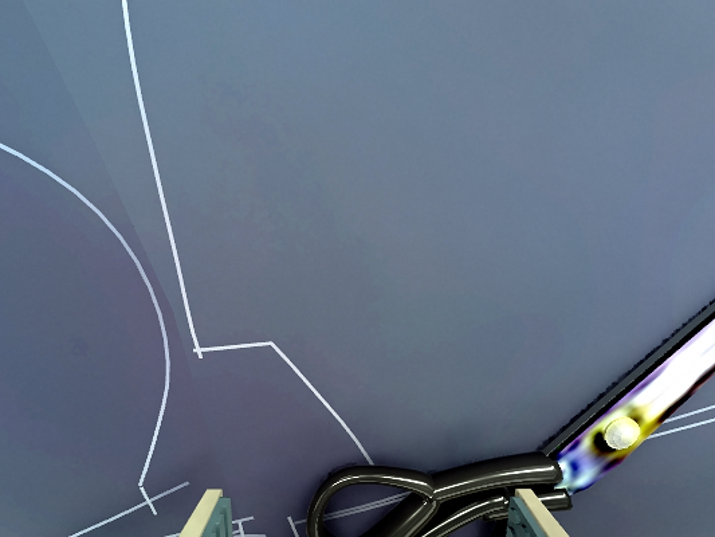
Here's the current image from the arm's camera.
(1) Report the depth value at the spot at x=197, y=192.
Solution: 110 millimeters
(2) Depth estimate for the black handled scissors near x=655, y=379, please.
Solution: 136 millimeters
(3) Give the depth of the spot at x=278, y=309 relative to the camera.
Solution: 122 millimeters
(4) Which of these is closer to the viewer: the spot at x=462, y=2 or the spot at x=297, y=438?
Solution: the spot at x=462, y=2
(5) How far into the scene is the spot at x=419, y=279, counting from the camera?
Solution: 126 millimeters
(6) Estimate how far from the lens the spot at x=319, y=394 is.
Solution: 132 millimeters
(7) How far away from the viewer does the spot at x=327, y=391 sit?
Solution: 132 millimeters
